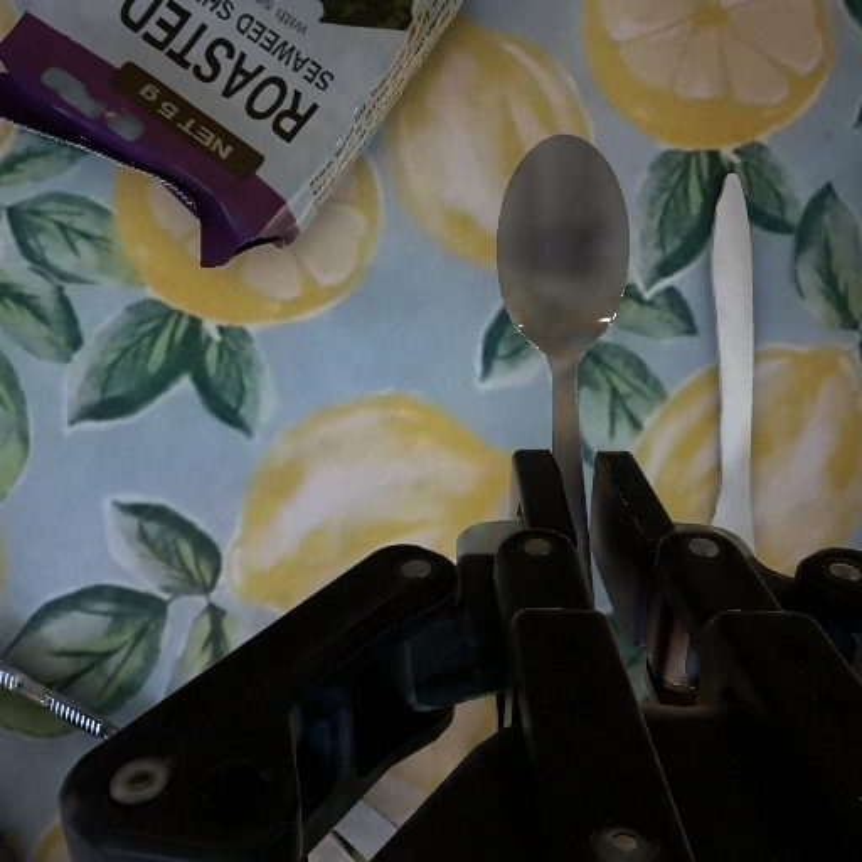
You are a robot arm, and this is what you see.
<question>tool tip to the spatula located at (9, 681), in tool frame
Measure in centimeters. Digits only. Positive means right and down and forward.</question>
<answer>[-14.5, 7.6, 3.5]</answer>
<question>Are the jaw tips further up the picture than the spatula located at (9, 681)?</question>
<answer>yes</answer>
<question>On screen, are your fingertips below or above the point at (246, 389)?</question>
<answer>below</answer>
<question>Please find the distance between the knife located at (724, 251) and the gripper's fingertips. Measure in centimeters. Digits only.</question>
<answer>12.1</answer>
